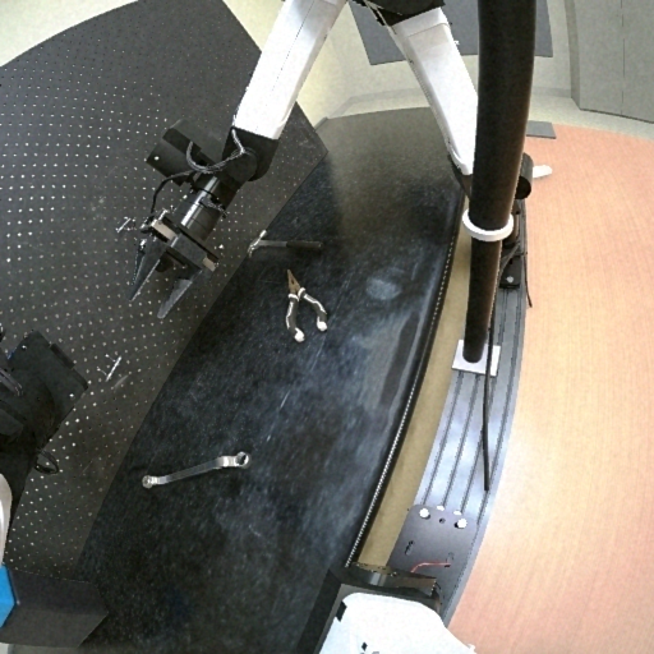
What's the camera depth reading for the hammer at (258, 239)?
651 millimeters

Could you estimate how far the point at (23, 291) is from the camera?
328 millimeters

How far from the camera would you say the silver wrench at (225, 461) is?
375 millimeters

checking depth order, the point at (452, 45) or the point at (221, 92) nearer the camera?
the point at (452, 45)

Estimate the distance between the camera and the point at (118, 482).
426 millimeters

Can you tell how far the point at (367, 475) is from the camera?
333 millimeters

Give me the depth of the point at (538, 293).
407 millimeters

